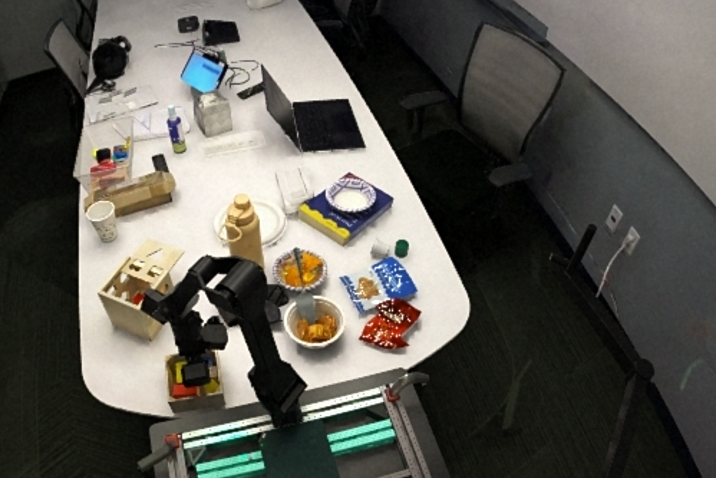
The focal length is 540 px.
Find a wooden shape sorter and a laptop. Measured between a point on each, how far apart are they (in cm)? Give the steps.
Wooden shape sorter: pixel (144, 326), depth ≈ 134.4 cm
Laptop: pixel (324, 118), depth ≈ 196.7 cm
Offset across the image ≈ 92.8 cm
Depth offset = 196.7 - 134.4 = 62.3 cm
Straight-line distance = sqrt(offset across the image^2 + depth offset^2) = sqrt(92.8^2 + 62.3^2) = 111.8 cm
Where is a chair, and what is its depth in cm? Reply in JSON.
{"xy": [523, 86], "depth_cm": 200.3}
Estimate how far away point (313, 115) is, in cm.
198.3
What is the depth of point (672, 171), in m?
1.639
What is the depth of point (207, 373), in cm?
113.9
